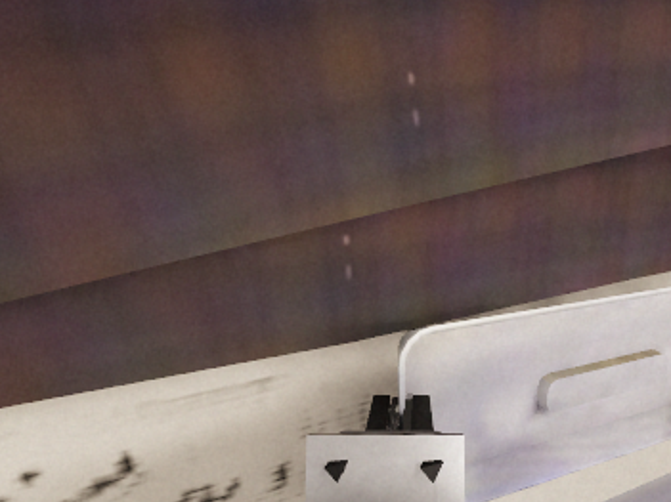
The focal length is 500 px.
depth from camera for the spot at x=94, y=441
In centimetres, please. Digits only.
22.0
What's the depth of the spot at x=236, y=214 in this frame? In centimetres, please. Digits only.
21.4
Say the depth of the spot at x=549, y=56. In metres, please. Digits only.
0.242
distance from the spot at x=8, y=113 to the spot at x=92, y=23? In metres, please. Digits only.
0.040
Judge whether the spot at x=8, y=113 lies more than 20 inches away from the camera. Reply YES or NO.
NO.
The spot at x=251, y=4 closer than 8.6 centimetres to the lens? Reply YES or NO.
NO.
